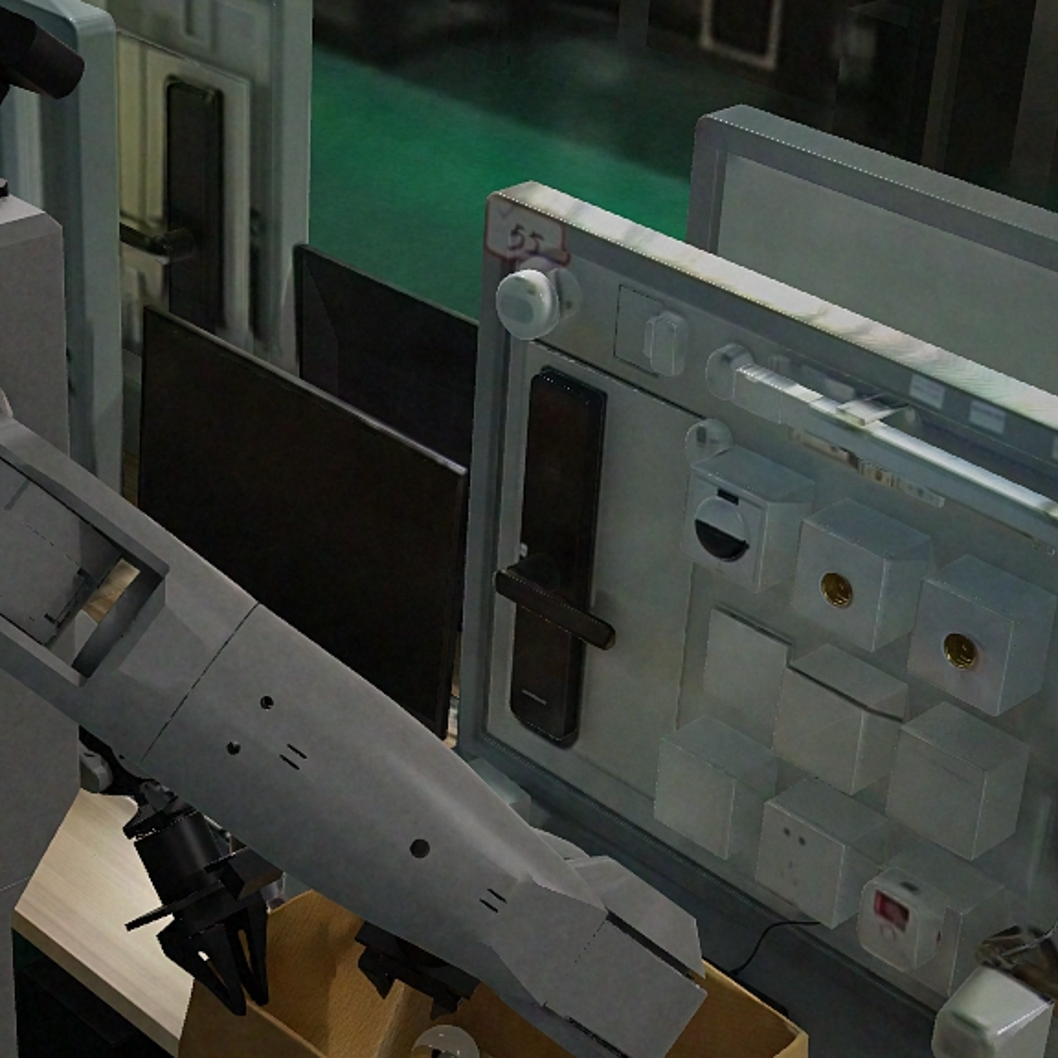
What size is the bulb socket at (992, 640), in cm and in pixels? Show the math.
Real span ≈ 10.9 cm
Opposite edges: (916, 604), (1044, 665)
Span in pixels = √((1044 − 916)² + (665 − 604)²) = 142 px
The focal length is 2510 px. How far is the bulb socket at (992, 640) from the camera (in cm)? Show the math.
Depth = focal length × real span / span in pixels = 2510 × 10.9 / 142 = 192.7 cm
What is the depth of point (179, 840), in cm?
188.9
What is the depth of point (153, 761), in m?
1.375
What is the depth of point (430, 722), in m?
2.542
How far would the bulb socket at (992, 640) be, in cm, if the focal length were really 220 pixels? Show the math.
Depth = focal length × real span / span in pixels = 220 × 10.9 / 142 = 16.9 cm
